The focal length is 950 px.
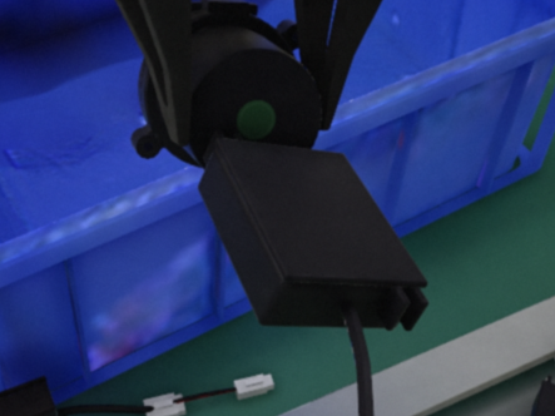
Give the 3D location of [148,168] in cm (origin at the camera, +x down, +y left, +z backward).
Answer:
(-3.1, 10.3, -74.9)

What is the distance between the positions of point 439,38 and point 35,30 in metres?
0.35

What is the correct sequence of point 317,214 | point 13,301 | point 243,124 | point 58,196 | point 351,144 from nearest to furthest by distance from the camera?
point 317,214 → point 243,124 → point 13,301 → point 351,144 → point 58,196

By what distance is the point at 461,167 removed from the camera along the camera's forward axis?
724 mm

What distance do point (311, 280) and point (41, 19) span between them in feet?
1.97

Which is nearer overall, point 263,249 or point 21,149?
point 263,249

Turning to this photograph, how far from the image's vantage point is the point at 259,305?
0.31 metres

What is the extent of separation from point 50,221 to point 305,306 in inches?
17.34

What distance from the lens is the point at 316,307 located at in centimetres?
31.0

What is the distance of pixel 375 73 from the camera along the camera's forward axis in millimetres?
838

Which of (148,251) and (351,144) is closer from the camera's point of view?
(148,251)

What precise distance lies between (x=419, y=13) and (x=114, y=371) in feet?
1.34

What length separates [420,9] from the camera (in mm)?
818

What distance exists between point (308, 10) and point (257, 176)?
87 mm

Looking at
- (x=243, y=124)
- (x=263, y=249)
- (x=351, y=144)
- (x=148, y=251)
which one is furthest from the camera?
(x=351, y=144)

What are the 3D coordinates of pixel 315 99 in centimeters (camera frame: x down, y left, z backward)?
(-4.2, -1.5, -36.5)

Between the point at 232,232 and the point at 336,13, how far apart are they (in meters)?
0.09

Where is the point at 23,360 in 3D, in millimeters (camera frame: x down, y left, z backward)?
(94, 157, -582)

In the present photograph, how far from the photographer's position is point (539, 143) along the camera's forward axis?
29.93 inches

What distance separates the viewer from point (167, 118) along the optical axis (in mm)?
357

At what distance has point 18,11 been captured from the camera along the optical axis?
804mm

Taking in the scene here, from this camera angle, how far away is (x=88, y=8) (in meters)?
0.84

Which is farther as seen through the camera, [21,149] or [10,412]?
[21,149]
